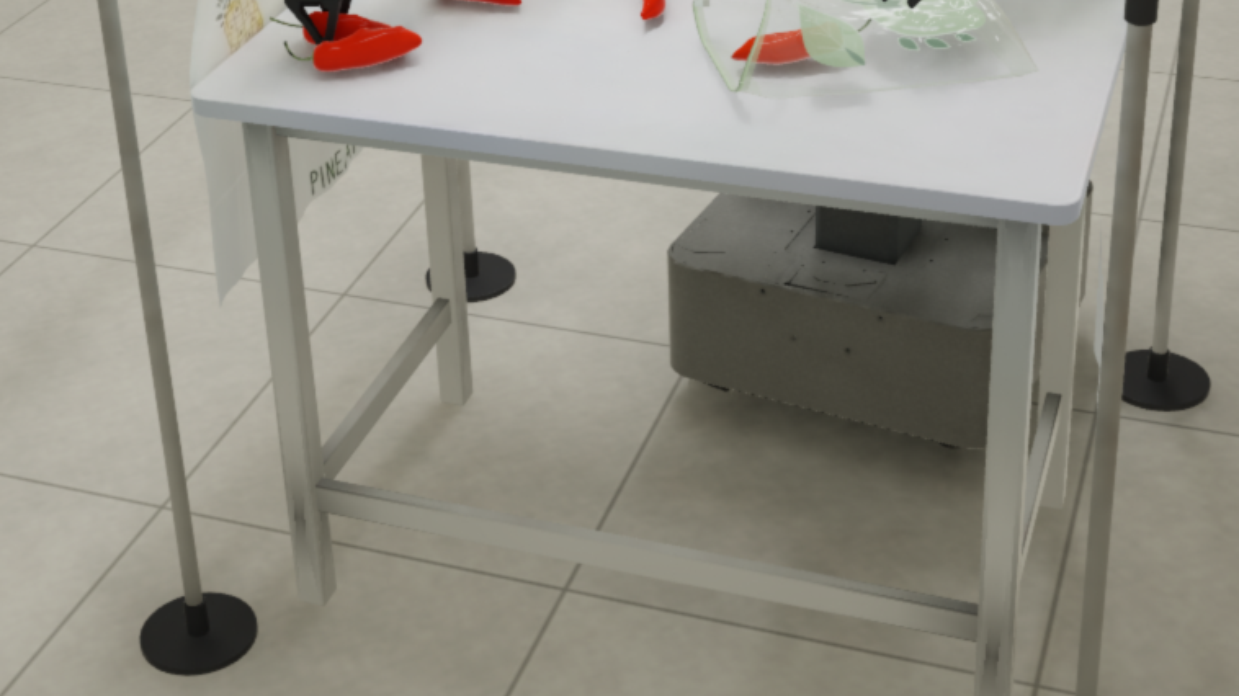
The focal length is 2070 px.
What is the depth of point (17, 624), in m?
2.69
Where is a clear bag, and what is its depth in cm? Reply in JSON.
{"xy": [896, 58], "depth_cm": 226.2}
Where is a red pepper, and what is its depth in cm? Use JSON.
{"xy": [391, 44], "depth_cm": 240.0}
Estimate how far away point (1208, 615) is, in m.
2.58
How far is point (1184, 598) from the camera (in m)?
2.62
